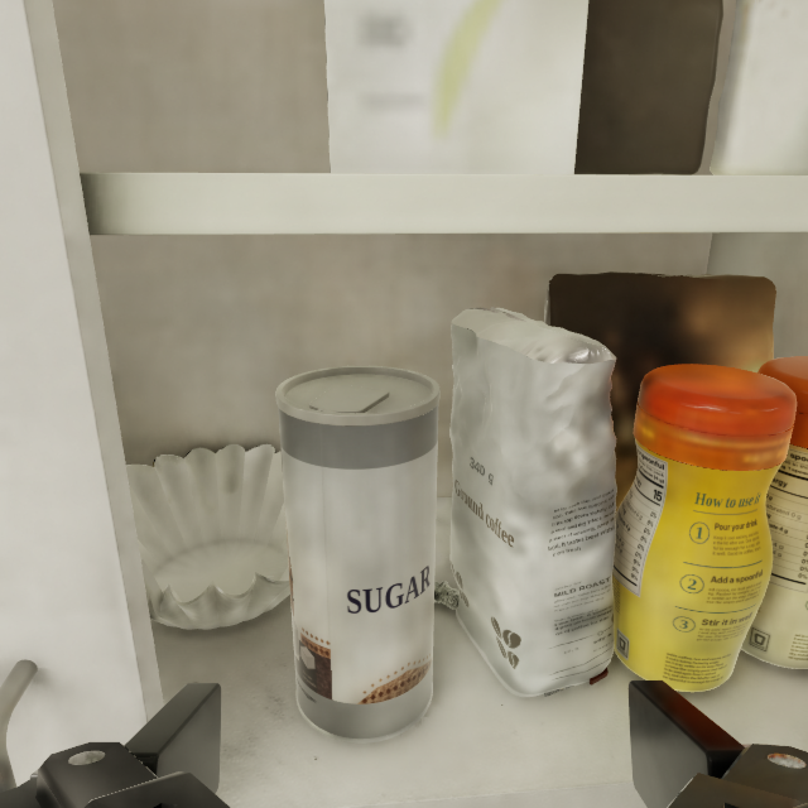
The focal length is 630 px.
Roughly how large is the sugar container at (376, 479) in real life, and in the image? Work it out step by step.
Actual size ≈ 19.2 cm
Opposite edges: (357, 366), (357, 743)
Size in pixels = 743 - 366 = 377 px
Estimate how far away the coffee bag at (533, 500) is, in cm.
34.5
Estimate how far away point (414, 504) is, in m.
0.29
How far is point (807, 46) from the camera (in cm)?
35.9
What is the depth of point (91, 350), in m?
0.20
